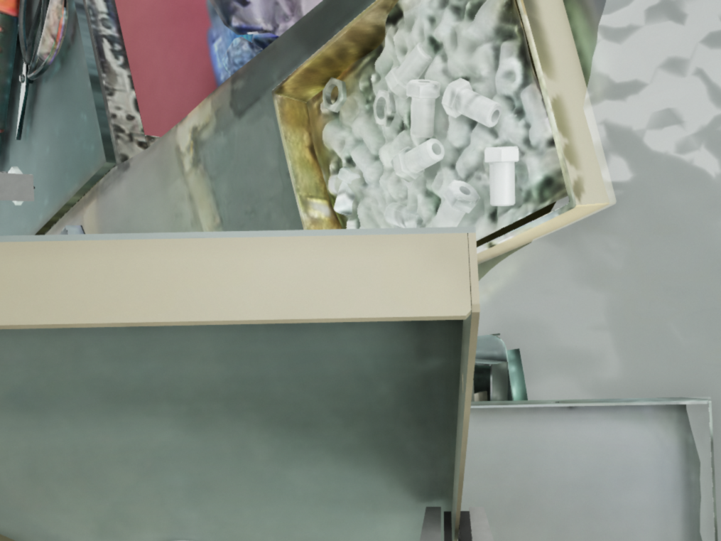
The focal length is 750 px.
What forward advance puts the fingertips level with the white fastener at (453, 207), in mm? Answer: 146 mm
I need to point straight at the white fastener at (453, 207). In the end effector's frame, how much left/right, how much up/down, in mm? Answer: right by 2 mm and up by 88 mm
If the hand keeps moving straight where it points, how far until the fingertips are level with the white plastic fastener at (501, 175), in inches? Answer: 5.3 in
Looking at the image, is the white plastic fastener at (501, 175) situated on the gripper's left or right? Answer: right
